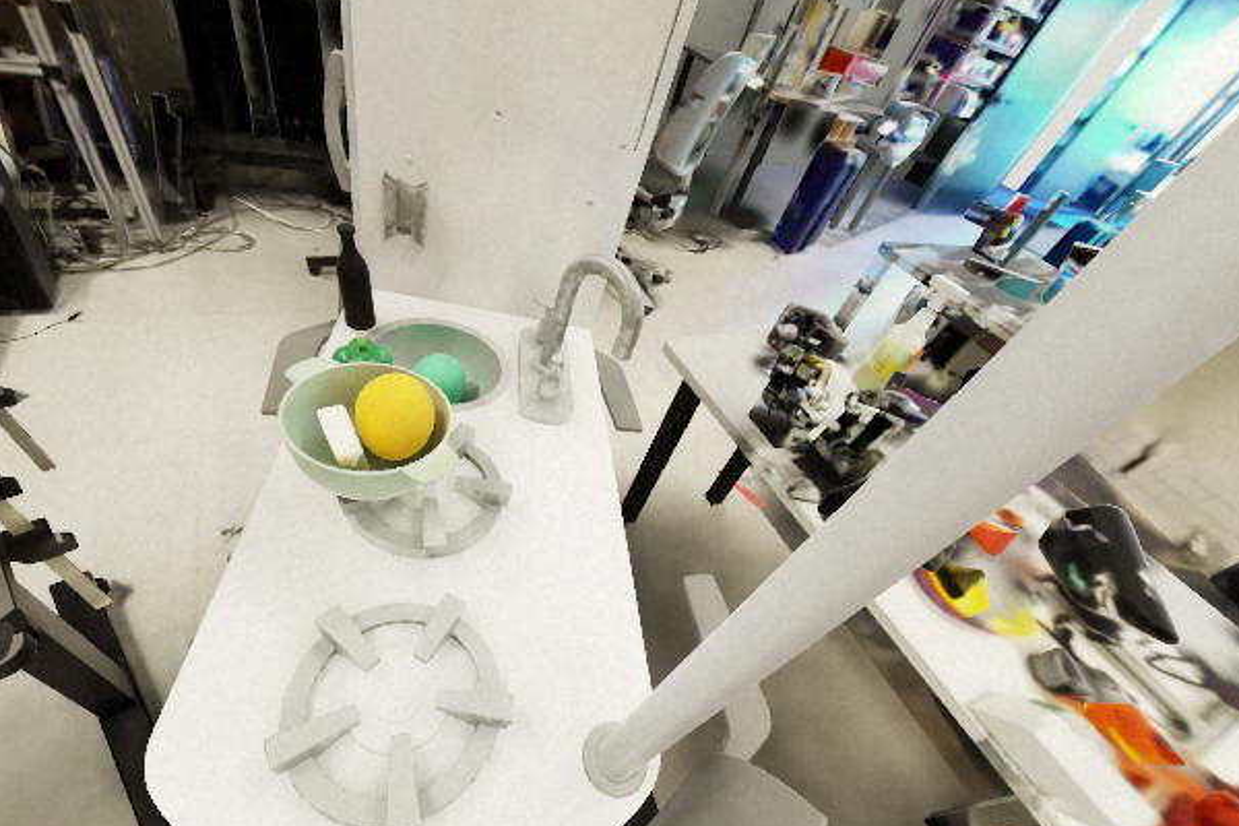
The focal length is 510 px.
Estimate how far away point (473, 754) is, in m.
0.302
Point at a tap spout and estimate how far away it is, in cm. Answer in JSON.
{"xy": [622, 283], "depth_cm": 44.3}
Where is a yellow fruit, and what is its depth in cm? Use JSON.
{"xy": [383, 426], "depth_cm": 36.6}
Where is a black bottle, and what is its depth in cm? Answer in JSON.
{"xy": [358, 286], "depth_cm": 51.6}
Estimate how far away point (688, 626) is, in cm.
141.3
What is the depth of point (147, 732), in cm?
93.1
